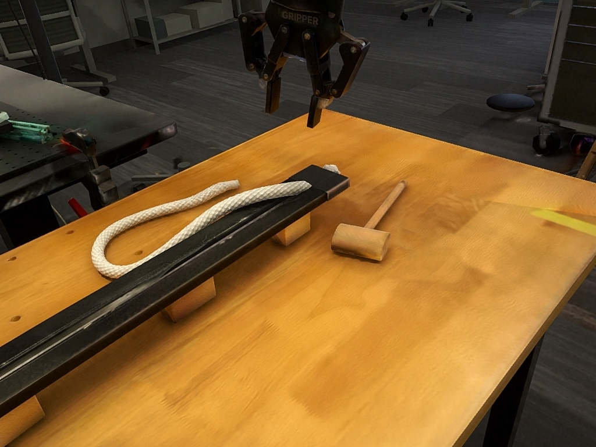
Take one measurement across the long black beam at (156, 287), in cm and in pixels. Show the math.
Actual span ≈ 7.4 cm
Opposite edges: (140, 264), (180, 320)
Span in pixels = sqrt((180 - 140)^2 + (320 - 264)^2) = 69 px
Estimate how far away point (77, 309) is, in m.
0.49
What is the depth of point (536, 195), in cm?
69.9
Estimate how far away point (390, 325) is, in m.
0.52
